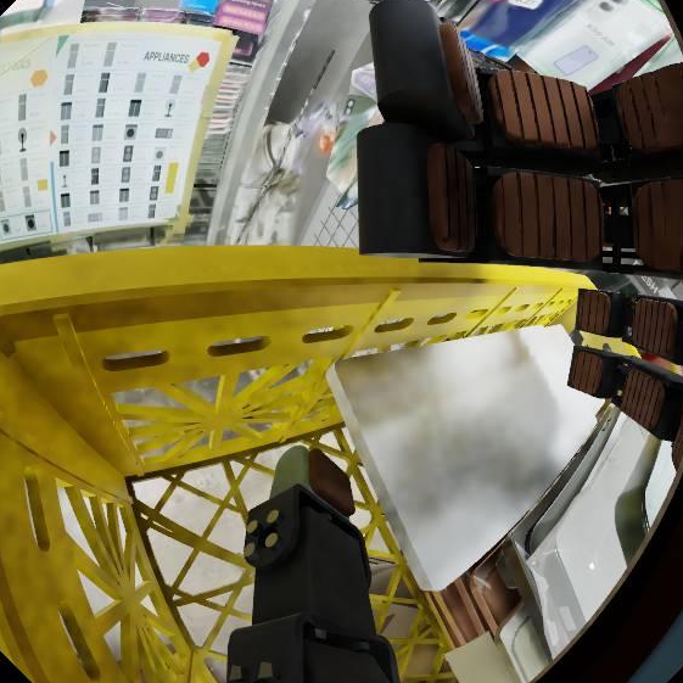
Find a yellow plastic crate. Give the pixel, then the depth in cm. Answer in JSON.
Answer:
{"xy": [60, 435], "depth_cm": 5.5}

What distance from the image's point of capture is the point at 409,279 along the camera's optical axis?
7.9 centimetres

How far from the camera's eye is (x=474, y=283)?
9.6cm

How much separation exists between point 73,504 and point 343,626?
6.8cm

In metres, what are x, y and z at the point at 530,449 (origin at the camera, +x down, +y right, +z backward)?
(0.045, 0.077, -0.113)

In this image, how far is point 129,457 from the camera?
9.4 centimetres

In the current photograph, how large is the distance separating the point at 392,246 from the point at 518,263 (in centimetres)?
3.4

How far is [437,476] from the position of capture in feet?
0.290

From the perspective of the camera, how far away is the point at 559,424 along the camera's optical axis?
0.434ft

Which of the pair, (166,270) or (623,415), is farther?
(623,415)

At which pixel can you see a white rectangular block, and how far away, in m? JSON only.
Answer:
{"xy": [492, 399], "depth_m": 0.119}

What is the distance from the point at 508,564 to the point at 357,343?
96mm

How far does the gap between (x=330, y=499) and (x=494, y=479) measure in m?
0.057

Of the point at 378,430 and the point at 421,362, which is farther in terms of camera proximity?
the point at 421,362

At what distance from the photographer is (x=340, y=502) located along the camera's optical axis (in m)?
0.084

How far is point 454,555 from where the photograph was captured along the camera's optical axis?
75 mm

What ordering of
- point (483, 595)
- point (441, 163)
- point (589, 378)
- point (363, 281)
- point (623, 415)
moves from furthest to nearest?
point (623, 415)
point (589, 378)
point (483, 595)
point (363, 281)
point (441, 163)

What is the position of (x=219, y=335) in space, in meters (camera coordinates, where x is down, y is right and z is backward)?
(-0.001, -0.025, -0.064)

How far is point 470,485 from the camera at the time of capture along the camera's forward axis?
3.59 inches
